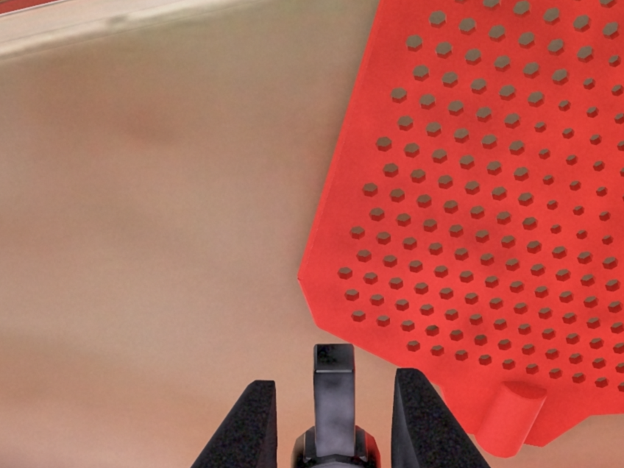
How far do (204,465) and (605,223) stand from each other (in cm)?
15.5

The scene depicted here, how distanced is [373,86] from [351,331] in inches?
2.81

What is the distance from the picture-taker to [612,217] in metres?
0.217

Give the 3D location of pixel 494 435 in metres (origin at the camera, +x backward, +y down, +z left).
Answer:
(-0.252, 0.057, -0.052)

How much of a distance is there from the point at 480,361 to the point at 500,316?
0.017 m

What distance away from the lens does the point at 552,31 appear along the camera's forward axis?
0.191 m

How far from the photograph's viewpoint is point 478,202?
0.216 meters

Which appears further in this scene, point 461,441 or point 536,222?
point 536,222

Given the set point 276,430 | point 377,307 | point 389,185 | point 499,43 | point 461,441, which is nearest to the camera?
point 461,441

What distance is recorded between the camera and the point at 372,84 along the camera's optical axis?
200 millimetres

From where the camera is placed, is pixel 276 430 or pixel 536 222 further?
pixel 536 222

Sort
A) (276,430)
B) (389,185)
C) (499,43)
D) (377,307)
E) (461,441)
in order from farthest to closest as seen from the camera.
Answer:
(377,307) > (389,185) > (499,43) > (276,430) > (461,441)

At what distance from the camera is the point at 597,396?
24.9 centimetres

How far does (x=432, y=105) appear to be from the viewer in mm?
203

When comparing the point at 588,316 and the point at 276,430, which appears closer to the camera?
the point at 276,430

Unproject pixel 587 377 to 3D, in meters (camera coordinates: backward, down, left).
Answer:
(-0.246, 0.040, -0.076)

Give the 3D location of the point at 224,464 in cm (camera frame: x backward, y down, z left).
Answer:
(-9.0, 2.3, 0.9)

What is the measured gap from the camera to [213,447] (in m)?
0.094

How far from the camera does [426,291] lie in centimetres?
23.2

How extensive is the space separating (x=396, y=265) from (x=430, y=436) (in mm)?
137

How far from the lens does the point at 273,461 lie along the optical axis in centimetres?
11.3

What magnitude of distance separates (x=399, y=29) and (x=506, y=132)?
1.41 inches
